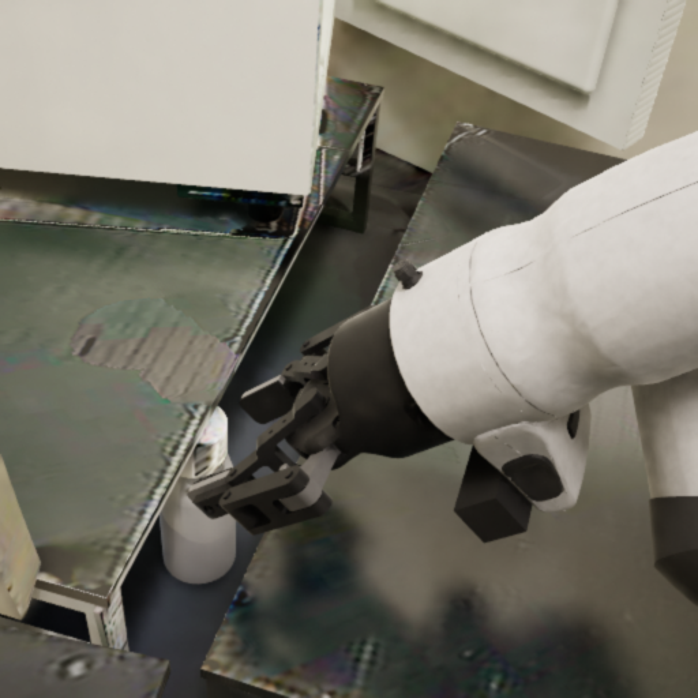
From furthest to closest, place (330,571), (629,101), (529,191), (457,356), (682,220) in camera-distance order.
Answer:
(529,191)
(629,101)
(330,571)
(457,356)
(682,220)

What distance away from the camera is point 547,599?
53.3cm

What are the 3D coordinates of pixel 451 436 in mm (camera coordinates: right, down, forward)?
(46, 39, 424)

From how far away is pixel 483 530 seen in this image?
454 millimetres

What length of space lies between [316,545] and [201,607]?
17.6 cm

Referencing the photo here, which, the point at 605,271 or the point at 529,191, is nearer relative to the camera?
the point at 605,271

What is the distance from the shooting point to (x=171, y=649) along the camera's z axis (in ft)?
2.15

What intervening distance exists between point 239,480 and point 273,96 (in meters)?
0.29

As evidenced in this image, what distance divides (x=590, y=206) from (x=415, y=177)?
73.6 cm

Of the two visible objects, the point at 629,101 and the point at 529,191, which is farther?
the point at 529,191

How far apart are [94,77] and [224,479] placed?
315 millimetres

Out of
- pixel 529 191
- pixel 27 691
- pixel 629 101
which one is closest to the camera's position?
pixel 27 691

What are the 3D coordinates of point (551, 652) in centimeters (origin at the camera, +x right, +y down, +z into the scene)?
(10.9, 16.3, 50.9)

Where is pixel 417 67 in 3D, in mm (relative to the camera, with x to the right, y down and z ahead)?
(73, -298, 1001)

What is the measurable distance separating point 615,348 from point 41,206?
0.52 metres

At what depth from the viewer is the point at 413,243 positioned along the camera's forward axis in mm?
770

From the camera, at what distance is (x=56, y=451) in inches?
22.09

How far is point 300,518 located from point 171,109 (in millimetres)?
341

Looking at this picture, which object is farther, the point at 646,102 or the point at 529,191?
the point at 529,191

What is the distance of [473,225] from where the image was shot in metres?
0.80

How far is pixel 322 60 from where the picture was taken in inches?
31.64

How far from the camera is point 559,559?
0.55m

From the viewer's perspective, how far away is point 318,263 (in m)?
0.98
